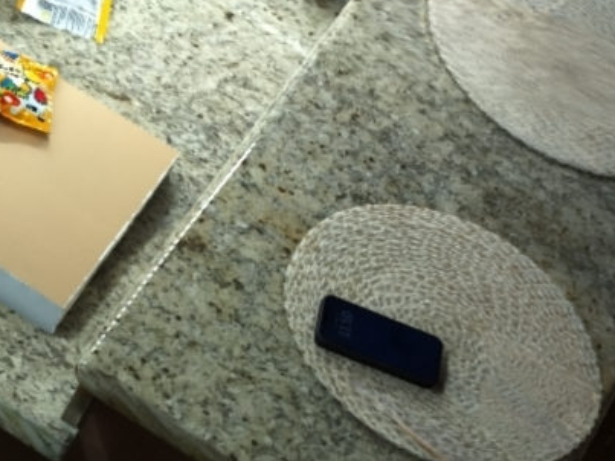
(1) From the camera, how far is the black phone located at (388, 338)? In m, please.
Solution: 3.76 m
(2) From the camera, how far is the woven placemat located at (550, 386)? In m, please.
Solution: 3.83 m
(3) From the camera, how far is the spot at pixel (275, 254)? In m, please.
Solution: 3.80 m
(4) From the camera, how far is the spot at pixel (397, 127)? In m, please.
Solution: 4.02 m
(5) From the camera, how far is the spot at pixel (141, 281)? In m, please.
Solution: 3.70 m
